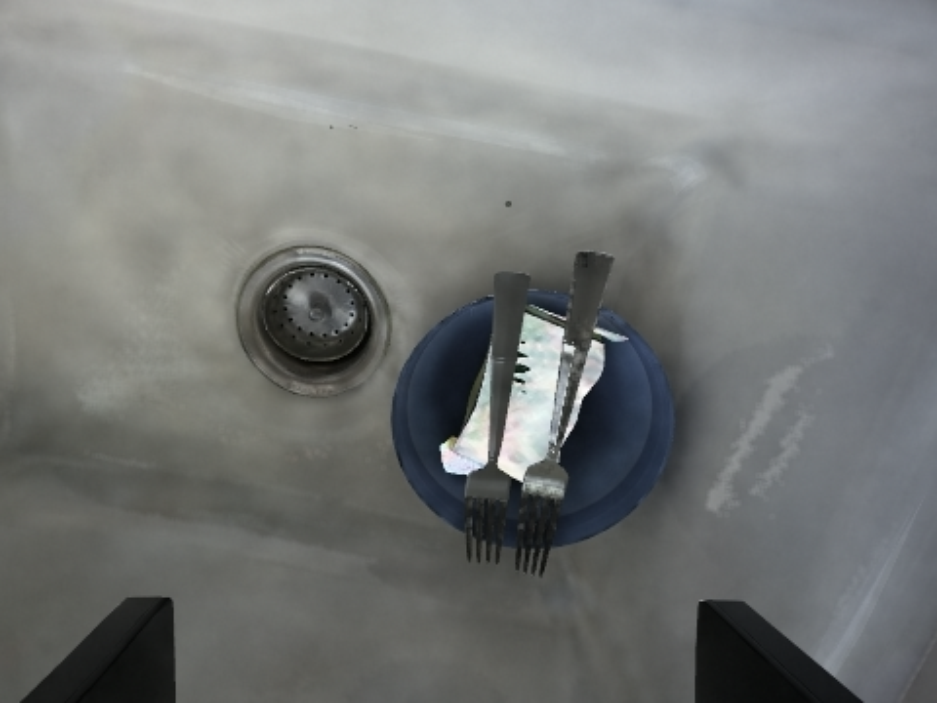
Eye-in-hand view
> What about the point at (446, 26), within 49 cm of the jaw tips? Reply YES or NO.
YES
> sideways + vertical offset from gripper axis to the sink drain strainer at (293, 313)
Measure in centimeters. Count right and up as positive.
-9.4, 6.3
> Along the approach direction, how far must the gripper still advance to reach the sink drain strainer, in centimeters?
36.1
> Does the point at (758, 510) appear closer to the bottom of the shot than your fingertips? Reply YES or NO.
NO
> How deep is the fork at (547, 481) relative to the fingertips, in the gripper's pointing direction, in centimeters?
26.8
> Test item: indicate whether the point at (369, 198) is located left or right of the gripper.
left
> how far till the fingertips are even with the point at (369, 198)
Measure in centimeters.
29.8
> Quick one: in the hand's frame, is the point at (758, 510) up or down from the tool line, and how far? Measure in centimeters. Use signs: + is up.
-3.8
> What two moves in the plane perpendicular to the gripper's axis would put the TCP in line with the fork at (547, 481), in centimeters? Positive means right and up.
8.5, -4.6
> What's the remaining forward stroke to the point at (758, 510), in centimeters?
18.3
